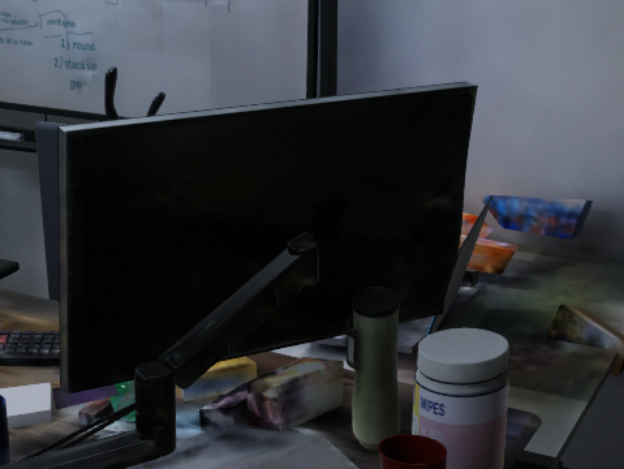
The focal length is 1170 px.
[INFO] camera depth of the wipes canister at pixel (456, 379): 1.44 meters
[INFO] true distance the wipes canister at pixel (456, 379) to pixel (121, 150): 0.50 meters
[INFO] camera-to-pixel (151, 142) distance: 1.45 meters
[INFO] distance camera to pixel (121, 150): 1.43 meters
[INFO] closest to lens, pixel (463, 270) or pixel (164, 226): Pixel (164, 226)
[INFO] pixel (12, 452) z distance from camera: 1.62 meters
[INFO] distance camera to pixel (325, 275): 1.64 meters
